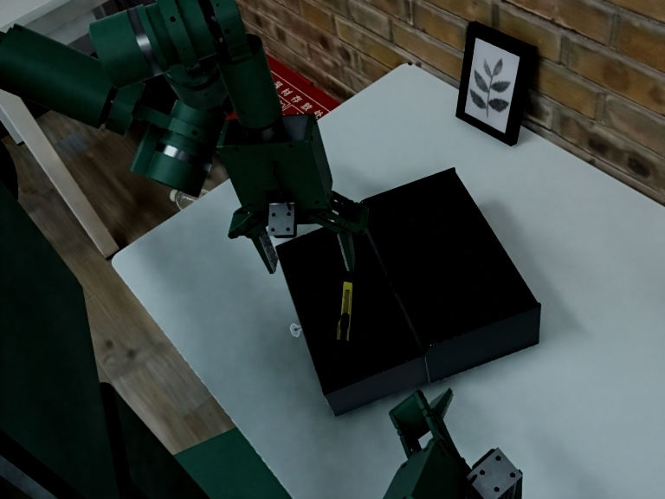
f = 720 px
Please determine whether the yellow utility knife seen at column 348, row 306 is closer to the camera than point column 38, row 462. Nope
How far away does point column 234, row 66 sit from the point where this was shot? Report lengths in cm. 60.2 cm
Compute the depth of the black box seen at column 467, row 291 in camera coordinates. Report lengths in cm. 84.3 cm
Which sits further from the lens, point column 359, row 440 or point column 566, row 139? Point column 566, row 139
Am I right that point column 566, row 230 is closer to the camera than point column 129, row 362, or not? Yep
Range to point column 337, row 430? Report lengths in cm. 83.7 cm
